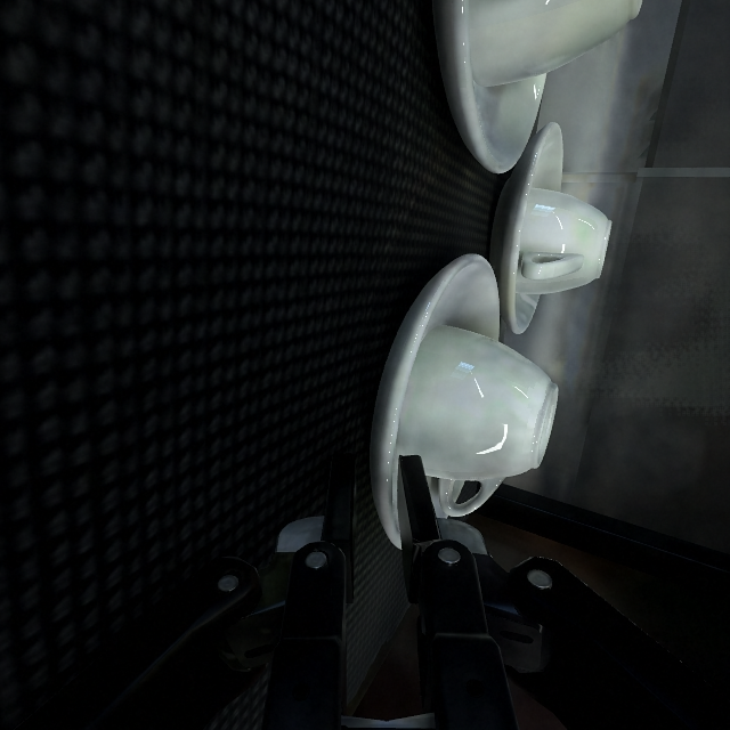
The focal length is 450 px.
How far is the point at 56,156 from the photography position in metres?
0.06

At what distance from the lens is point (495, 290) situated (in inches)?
8.05

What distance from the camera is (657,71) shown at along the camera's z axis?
27.7 centimetres

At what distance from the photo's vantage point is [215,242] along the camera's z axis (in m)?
0.09

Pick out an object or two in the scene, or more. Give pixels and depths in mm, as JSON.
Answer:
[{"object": "saucer", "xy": [465, 307], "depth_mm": 203}]

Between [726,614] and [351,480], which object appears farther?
[726,614]

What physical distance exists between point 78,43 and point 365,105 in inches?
3.13

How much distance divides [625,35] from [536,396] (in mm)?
267

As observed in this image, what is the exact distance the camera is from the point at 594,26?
141 mm

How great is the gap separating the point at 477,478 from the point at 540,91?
173 mm

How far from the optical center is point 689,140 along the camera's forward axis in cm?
27.7

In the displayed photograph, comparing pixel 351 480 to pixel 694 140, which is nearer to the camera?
pixel 351 480

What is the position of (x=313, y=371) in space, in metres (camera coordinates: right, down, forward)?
(-0.015, 0.002, 0.127)

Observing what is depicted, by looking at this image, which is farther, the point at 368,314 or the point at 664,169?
the point at 664,169

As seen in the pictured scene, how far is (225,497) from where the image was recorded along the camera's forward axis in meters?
0.10

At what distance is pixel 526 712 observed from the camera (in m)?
0.22

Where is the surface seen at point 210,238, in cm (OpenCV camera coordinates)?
(-3.0, -2.4, 8.7)

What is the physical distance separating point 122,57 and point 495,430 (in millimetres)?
139
